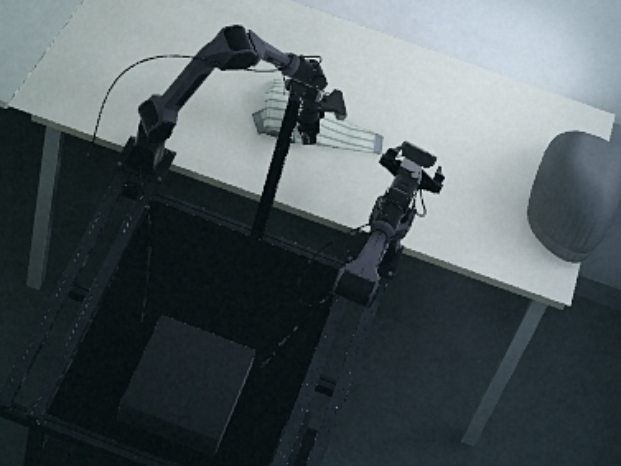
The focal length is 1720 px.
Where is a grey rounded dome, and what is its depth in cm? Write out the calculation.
Position in the image: (580, 168)
Edge pixels: (555, 255), (595, 135)
Size in the image = √((595 - 555)² + (255 - 135)²) = 126 px
Actual size ≈ 31.7 cm
Distance from the camera = focal length × actual size / size in the image = 1720 × 31.7 / 126 = 432.7 cm
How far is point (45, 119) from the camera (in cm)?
428.2
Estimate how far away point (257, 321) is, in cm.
402.3
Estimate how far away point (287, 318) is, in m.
4.047
